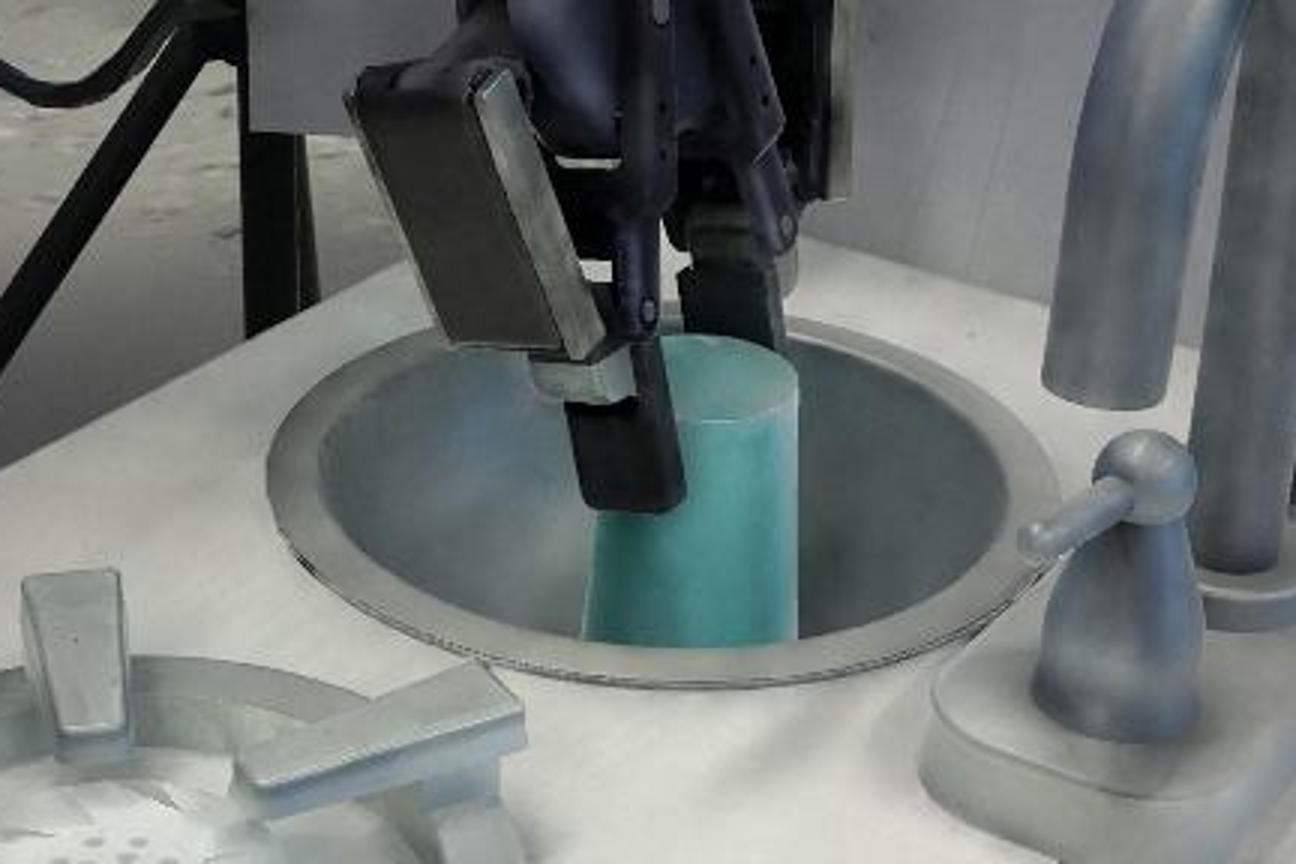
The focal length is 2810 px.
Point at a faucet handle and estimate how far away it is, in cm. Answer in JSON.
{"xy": [1087, 664], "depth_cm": 47.2}
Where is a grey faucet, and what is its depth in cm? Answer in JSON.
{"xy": [1237, 520], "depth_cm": 50.8}
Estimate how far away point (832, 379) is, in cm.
64.0
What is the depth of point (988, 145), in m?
0.662
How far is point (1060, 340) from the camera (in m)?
0.419
